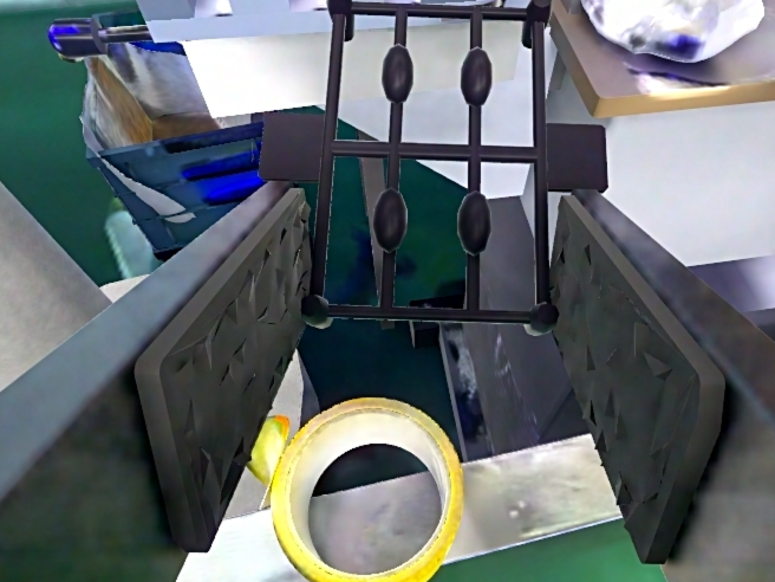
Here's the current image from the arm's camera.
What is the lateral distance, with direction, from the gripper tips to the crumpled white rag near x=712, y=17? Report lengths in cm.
13.5 cm right, approximately.
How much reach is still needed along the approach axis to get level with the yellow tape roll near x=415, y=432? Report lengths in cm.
I'd say 13.0 cm.
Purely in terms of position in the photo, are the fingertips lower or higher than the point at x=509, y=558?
In the photo, the fingertips appear higher than the point at x=509, y=558.
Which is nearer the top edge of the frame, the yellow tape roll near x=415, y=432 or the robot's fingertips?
The robot's fingertips are closer to the top edge than the yellow tape roll near x=415, y=432.
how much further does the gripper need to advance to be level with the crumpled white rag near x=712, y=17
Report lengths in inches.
Around 8.0 in forward.
